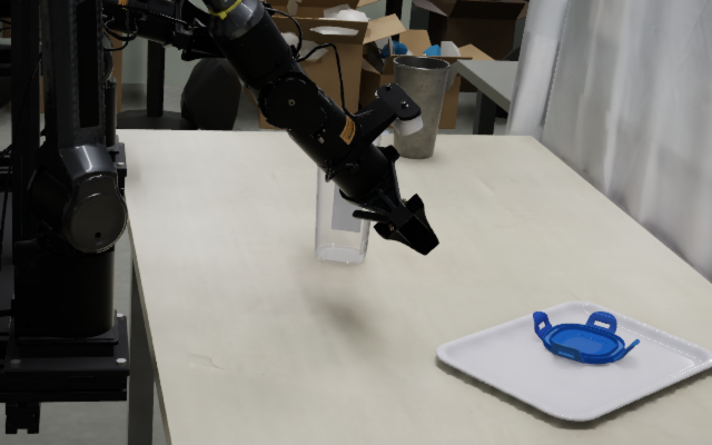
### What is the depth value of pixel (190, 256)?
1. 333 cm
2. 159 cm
2. 159 cm

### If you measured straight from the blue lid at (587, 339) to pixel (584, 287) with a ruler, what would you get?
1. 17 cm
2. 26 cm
1. 17 cm

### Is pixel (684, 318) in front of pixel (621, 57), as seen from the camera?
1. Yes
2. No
1. Yes

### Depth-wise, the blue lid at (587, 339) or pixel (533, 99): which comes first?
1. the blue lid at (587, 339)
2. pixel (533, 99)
1. the blue lid at (587, 339)

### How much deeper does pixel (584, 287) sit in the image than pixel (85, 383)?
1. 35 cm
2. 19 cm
1. 35 cm

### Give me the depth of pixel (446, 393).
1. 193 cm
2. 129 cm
2. 129 cm

